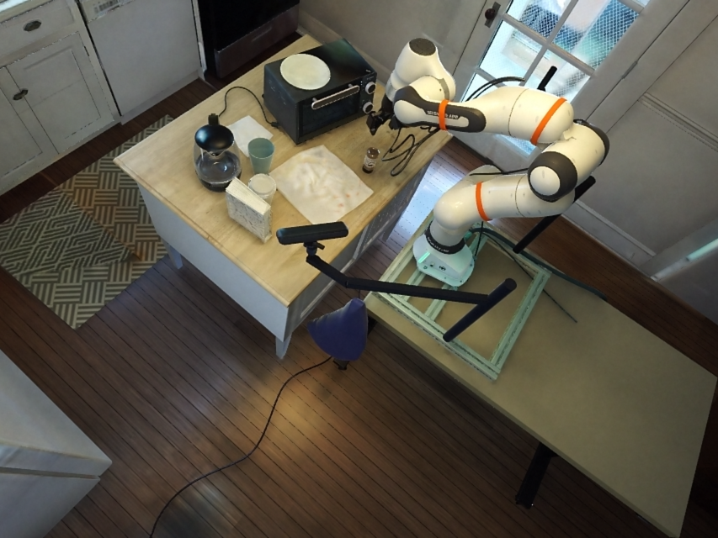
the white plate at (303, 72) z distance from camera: 1.59 m
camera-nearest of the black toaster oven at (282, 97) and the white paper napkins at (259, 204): the white paper napkins
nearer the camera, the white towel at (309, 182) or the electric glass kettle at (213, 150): the electric glass kettle
